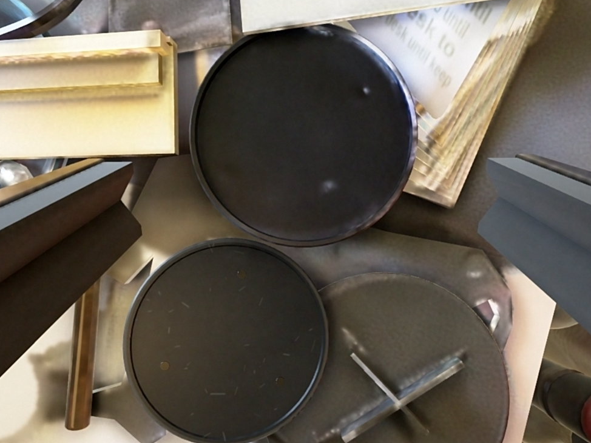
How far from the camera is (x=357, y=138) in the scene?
14.6cm

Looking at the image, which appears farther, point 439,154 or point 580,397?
point 580,397

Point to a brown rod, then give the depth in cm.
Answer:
(84, 319), 17.0 cm

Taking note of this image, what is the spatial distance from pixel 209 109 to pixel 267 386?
10.0 centimetres

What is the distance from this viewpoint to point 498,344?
0.570ft

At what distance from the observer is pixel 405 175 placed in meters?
0.144

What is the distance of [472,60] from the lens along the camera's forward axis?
14.9 centimetres

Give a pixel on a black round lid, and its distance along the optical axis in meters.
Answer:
(298,119), 0.147 meters

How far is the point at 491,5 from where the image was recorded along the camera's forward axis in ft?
0.482

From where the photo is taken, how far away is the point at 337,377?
0.562 ft

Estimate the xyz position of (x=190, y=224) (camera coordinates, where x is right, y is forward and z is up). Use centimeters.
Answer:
(-4.3, 17.7, -0.1)

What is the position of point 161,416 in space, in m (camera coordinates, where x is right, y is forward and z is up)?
(-0.047, 0.151, -0.068)

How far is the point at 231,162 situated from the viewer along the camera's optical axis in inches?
5.77

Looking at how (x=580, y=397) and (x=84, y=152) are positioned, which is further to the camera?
(x=580, y=397)

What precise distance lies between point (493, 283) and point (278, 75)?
0.383ft

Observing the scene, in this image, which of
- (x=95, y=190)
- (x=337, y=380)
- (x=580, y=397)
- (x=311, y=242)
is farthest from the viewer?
(x=580, y=397)

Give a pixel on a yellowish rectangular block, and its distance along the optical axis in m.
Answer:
(34,81), 0.155 m

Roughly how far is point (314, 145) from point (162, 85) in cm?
5.9

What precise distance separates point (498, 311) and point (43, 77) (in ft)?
0.636

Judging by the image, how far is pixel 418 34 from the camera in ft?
0.498
